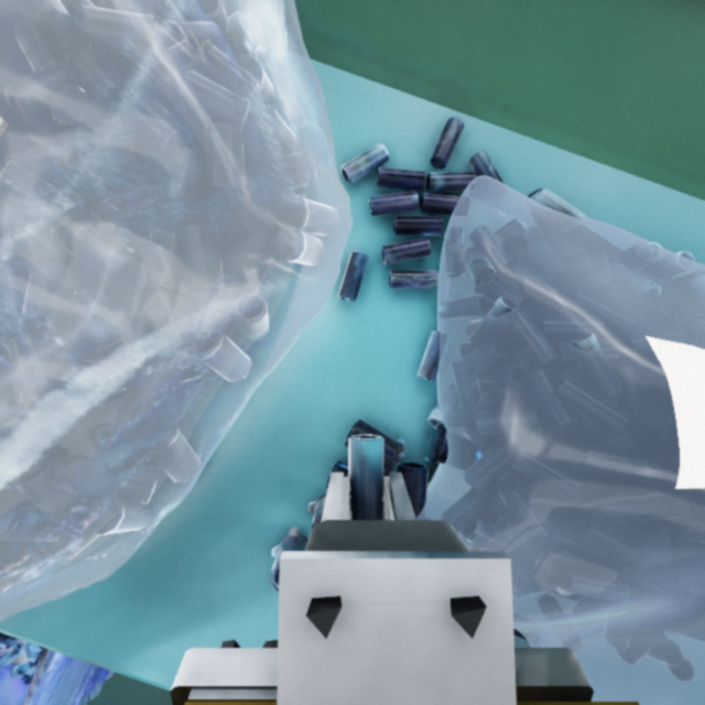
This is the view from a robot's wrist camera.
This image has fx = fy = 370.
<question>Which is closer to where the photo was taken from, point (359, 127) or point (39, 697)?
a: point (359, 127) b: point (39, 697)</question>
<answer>a</answer>
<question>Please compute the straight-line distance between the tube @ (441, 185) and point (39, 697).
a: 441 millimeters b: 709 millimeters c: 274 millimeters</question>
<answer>b</answer>
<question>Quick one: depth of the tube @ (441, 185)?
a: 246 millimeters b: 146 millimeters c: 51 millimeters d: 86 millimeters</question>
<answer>a</answer>
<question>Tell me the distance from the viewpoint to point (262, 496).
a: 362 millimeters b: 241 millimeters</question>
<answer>b</answer>
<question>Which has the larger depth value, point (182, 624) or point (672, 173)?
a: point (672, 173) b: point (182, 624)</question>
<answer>a</answer>
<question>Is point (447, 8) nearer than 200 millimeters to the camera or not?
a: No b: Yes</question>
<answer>a</answer>
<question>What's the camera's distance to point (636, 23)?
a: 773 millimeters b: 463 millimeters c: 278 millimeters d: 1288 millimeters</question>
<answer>c</answer>
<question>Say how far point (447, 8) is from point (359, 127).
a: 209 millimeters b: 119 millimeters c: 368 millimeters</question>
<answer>b</answer>
